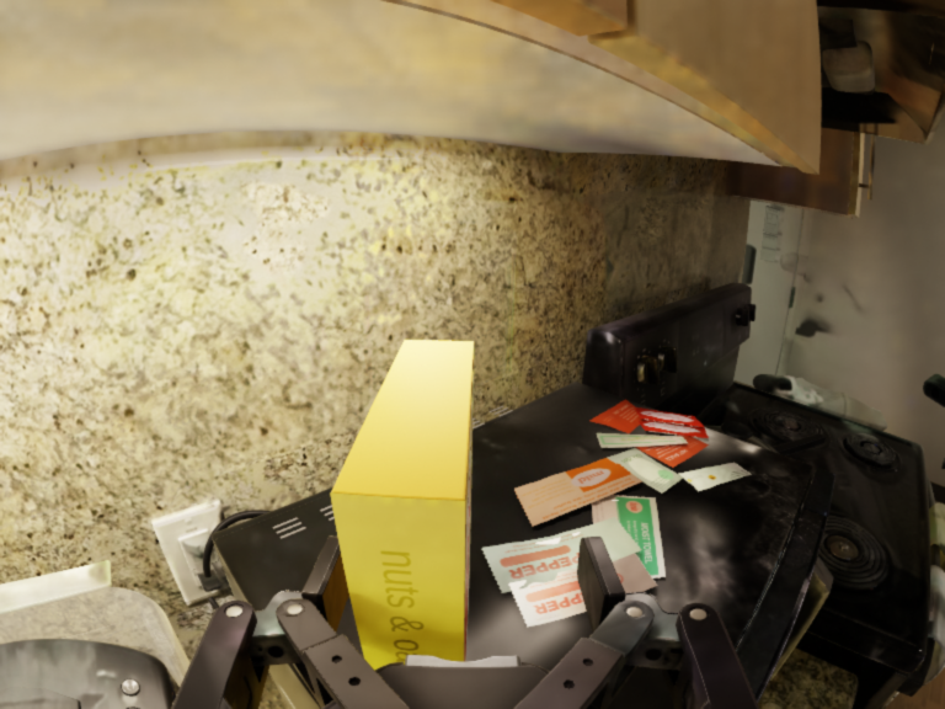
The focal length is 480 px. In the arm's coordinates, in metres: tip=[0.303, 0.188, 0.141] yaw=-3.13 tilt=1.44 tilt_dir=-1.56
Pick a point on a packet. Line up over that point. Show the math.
Packet: pixel (645, 531)
Where the gripper would land: (463, 679)
Gap right in the picture ≈ 0.137 m
Gap up in the picture ≈ 0.123 m
Picture right, in the arm's axes = (cos(yaw), sin(yaw)) = (cos(-3.13), sin(-3.13)) = (-1.000, -0.012)
Picture up, in the arm's axes = (-sin(yaw), cos(yaw)) = (0.012, -1.000)
Move = gap right * picture right + gap up * picture up = 0.137 * (-1.000, -0.012) + 0.123 * (0.012, -1.000) = (-0.136, -0.125) m
Target = tip + move = (0.303, 0.188) + (-0.136, -0.125) = (0.167, 0.063) m
Distance to move = sqrt((-0.136)^2 + (-0.125)^2) = 0.185 m
Lined up to begin with (within 0.02 m)? 0.185 >= 0.02, so no
